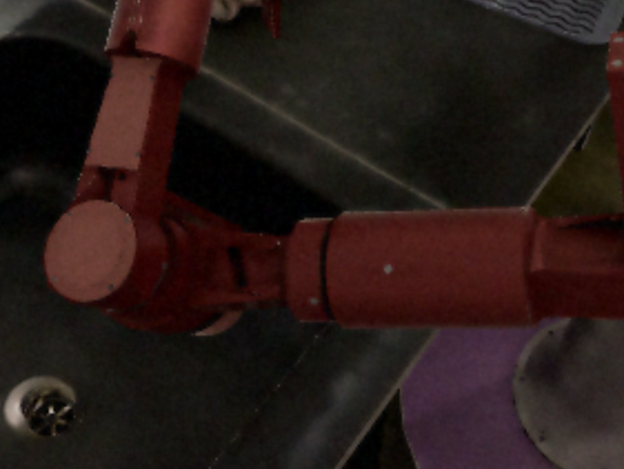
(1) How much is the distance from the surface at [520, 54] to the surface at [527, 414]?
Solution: 53.7 cm
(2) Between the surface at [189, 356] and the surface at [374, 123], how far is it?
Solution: 29.3 cm
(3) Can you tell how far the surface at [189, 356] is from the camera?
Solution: 106.8 cm
